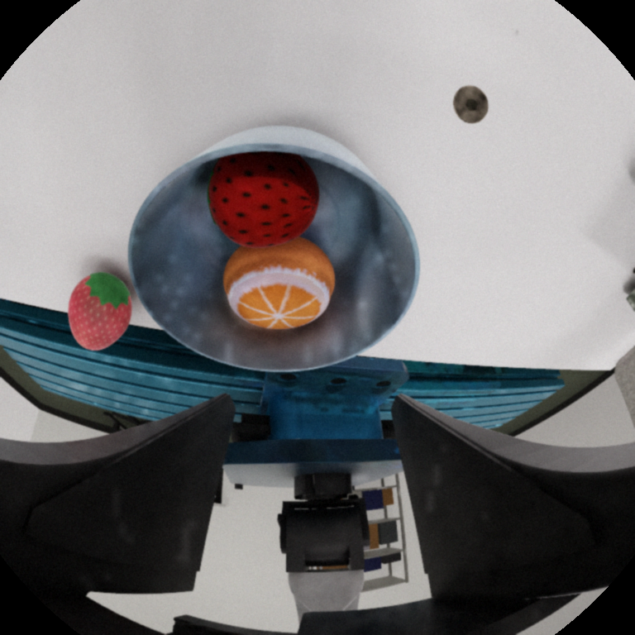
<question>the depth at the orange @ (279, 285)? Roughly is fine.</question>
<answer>0.11 m</answer>
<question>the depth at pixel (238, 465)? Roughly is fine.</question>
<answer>0.21 m</answer>
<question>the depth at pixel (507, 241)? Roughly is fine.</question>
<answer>0.14 m</answer>
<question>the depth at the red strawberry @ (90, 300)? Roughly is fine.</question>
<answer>0.13 m</answer>
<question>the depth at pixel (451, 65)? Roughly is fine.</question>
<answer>0.07 m</answer>
